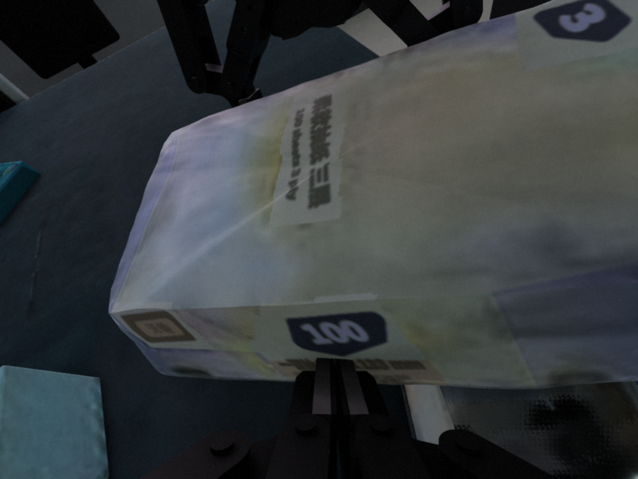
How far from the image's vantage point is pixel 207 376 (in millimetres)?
149

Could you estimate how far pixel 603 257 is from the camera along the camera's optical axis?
0.070 metres

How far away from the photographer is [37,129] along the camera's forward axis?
0.505m

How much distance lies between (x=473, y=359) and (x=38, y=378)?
0.252 m

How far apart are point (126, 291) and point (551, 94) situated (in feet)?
0.548

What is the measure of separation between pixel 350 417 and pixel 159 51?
674 millimetres

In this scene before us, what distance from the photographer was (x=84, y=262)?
305 millimetres

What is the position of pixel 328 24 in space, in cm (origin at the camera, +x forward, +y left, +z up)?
(13.9, -0.5, 10.1)

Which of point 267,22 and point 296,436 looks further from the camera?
point 267,22

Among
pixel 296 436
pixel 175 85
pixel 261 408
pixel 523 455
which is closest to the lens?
pixel 296 436

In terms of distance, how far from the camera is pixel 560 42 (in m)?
0.097

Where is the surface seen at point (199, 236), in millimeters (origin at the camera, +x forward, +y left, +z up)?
(117, 47, 1)

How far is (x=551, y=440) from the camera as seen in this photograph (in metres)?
0.136

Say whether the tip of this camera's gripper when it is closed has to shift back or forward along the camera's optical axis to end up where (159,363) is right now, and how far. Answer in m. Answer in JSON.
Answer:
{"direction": "forward", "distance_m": 0.037}

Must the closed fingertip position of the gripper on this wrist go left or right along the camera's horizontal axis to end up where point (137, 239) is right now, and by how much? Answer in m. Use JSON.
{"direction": "left", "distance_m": 0.089}

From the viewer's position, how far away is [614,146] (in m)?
0.077

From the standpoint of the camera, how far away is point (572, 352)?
3.39 inches

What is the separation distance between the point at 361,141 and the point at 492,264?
5.8cm

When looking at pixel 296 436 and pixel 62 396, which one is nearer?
pixel 296 436

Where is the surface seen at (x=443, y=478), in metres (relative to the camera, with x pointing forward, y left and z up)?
(0.063, -0.027, -0.051)

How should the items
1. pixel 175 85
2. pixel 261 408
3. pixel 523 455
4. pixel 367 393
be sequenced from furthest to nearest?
pixel 175 85 > pixel 261 408 > pixel 523 455 > pixel 367 393

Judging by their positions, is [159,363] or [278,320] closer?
[278,320]

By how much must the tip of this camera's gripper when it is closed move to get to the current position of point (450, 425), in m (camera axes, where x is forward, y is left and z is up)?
(0.039, -0.060, -0.037)

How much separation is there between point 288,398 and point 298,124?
164 millimetres

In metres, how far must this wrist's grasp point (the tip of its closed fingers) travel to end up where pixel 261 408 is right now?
0.107

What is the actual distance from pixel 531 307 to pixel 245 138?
121 millimetres

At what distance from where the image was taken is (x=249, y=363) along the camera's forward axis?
0.418ft
